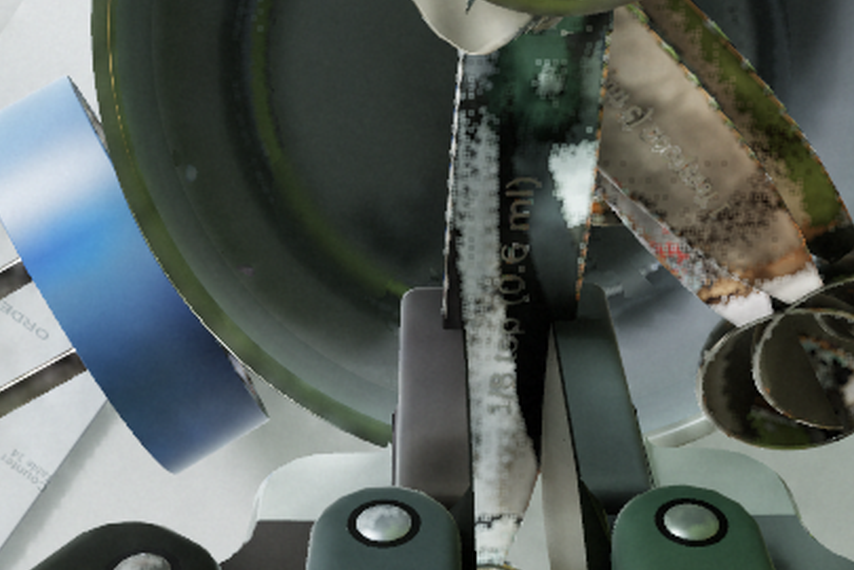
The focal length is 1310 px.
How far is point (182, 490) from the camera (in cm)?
37.5
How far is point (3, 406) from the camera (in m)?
0.269
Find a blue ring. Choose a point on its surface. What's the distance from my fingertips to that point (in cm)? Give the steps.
Where the fingertips would meet: pixel (500, 361), depth: about 14.8 cm
Blue ring: pixel (112, 330), depth: about 26.2 cm
Ahead = object depth - fingertip depth = 26.2 - 14.8 = 11.4 cm
Right of the fingertips: about -7.0 cm
Down from the fingertips: about -0.1 cm
Total distance = sqrt(ahead^2 + right^2 + down^2) = sqrt(11.4^2 + (-7.0)^2 + (-0.1)^2) = 13.4 cm
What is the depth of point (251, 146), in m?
0.355
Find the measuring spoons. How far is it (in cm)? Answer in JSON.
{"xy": [547, 119], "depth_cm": 11.8}
